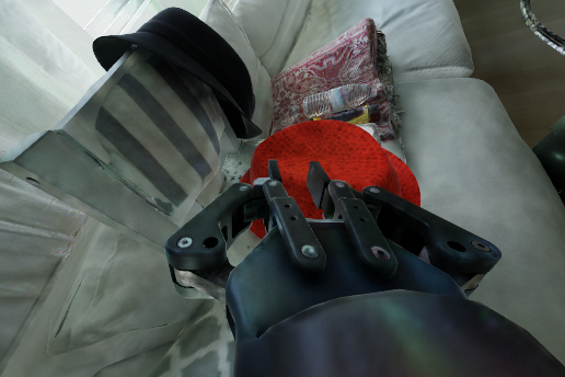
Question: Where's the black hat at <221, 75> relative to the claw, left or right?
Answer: left

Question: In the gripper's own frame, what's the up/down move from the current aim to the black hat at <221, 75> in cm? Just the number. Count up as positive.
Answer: 6.9

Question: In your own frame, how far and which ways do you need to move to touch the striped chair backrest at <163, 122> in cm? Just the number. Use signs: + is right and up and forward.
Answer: [-13.4, 2.2, 8.2]

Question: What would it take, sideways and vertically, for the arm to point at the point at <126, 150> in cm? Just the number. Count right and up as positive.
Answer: [-15.7, 0.5]

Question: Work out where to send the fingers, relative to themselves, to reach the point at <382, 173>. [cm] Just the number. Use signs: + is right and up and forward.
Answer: [10.3, -2.2, 3.8]

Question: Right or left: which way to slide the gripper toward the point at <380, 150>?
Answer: right

